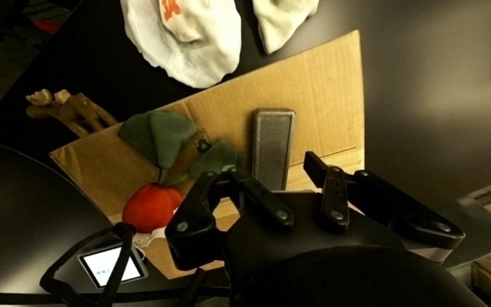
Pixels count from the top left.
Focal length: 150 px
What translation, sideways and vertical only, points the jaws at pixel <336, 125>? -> Right: 3.9 inches, then up: 0.9 inches.
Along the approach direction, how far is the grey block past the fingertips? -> 1.2 inches.
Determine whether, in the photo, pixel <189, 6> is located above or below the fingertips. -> Above.
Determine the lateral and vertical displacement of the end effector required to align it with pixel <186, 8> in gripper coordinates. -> Left: 6.0 inches, then up: 8.6 inches.
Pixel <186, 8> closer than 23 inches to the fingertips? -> Yes.
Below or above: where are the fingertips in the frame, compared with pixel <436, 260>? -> Above.
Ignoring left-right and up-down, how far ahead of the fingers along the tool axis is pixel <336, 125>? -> 2.3 inches.
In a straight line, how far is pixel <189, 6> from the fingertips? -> 14.2 inches.
